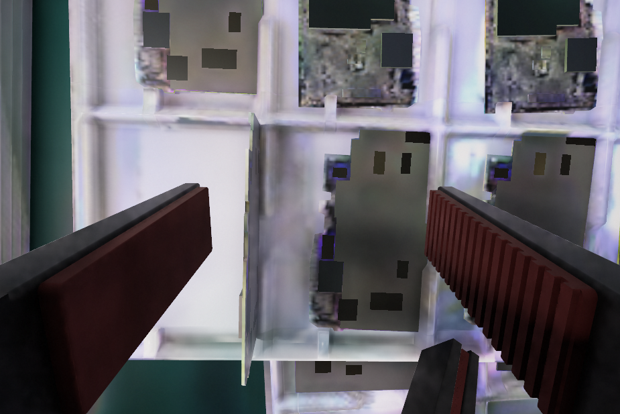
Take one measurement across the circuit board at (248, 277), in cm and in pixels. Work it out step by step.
Physical size ≈ 9.6 cm
Edges: (245, 385), (253, 112)
Size in the image = √((253 − 245)² + (385 − 112)²) = 273 px
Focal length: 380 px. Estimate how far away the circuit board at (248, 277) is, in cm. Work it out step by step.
Distance = focal length × physical size / size in the image = 380 × 9.6 / 273 = 13.4 cm
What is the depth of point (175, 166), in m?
0.171
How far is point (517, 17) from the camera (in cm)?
16.9
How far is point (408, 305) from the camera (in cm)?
17.8
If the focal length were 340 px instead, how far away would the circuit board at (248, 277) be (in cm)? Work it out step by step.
Distance = focal length × physical size / size in the image = 340 × 9.6 / 273 = 12.0 cm
